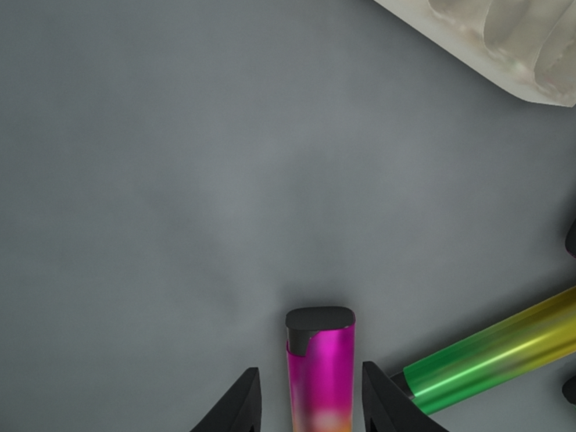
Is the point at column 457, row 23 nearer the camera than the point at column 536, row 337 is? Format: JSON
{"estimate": true}
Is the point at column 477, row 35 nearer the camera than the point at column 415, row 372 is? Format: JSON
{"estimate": true}
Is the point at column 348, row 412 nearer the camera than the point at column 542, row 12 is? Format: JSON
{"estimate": false}
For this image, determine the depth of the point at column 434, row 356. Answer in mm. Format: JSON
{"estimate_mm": 122}
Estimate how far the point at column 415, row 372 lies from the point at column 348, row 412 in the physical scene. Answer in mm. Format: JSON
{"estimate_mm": 26}
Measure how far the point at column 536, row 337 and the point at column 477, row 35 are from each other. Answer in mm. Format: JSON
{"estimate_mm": 89}
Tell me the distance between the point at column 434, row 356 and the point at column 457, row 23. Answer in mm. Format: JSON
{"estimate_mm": 98}
